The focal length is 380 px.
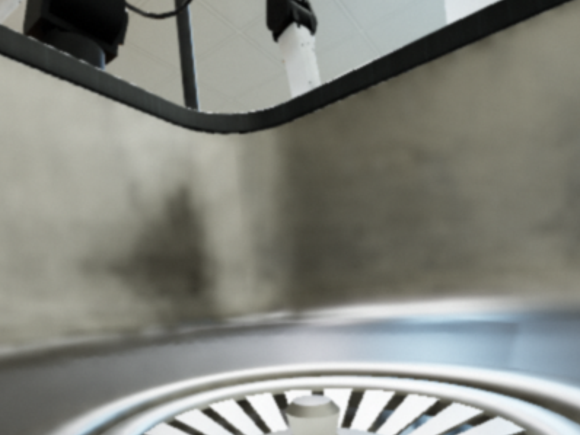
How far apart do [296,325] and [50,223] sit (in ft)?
0.606

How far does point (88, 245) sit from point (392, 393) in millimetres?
217

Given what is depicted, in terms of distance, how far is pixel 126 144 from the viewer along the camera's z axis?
0.293 meters

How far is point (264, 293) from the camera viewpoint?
0.337m

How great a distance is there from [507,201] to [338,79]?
6.48 inches

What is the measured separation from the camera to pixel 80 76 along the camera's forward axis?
27.3cm

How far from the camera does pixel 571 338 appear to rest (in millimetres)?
150

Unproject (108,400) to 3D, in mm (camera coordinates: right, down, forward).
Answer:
(-49, 50, 89)

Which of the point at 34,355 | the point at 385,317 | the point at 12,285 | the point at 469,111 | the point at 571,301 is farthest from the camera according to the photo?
the point at 469,111

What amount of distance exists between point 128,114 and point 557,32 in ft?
0.937

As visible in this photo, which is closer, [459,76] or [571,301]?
[571,301]

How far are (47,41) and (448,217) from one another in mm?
401

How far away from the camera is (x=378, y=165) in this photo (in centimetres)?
31.8

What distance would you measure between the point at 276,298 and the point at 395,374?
223 mm

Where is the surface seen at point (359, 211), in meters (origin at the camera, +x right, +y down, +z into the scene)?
(0.052, 0.001, 0.318)

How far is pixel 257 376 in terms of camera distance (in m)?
0.121

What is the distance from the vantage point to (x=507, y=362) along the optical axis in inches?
4.60

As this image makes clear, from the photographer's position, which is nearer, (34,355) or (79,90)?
(34,355)

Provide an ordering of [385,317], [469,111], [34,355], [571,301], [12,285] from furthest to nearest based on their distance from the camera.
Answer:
[469,111]
[385,317]
[571,301]
[12,285]
[34,355]

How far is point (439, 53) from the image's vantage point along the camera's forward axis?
1.016 ft

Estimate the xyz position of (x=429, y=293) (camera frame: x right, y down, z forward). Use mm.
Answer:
(94, 57, 270)

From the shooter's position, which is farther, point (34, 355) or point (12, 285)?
point (12, 285)

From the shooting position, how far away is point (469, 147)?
0.286 meters
